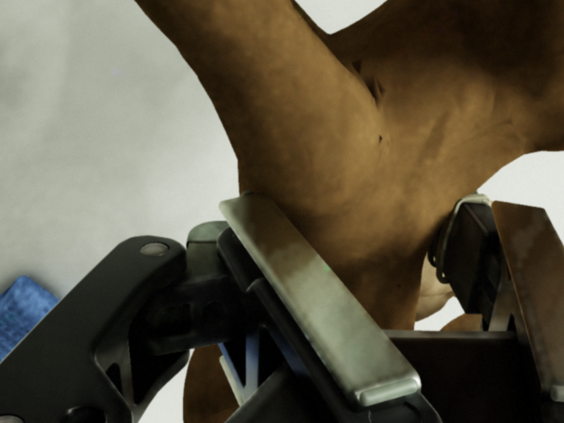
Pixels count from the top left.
Q1. Who's closer to the camera, the surface at (309, 419) or the surface at (529, 69)?
A1. The surface at (309, 419).

Q2. Distance of the surface at (411, 336) from the lens? Measure in centimetres.
A2. About 9.9 cm.

Q3. Which one is closer up, the surface at (148, 213) or the surface at (463, 215)?
A3. The surface at (463, 215).

Q4. What distance separates the surface at (259, 162) from the surface at (529, 69)? Measure in centimetres.
A4. About 5.5 cm.

Q5. Estimate the real-world distance between the surface at (463, 215) and the surface at (309, 419). Measure in centimetres.
A5. About 8.0 cm.

Q6. depth from camera for the surface at (181, 184)
Measure in centimetres.
A6. About 24.0 cm.

Q7. Would you say the surface at (259, 162) sits under 20 cm away from the camera? True or false?
A7. True.

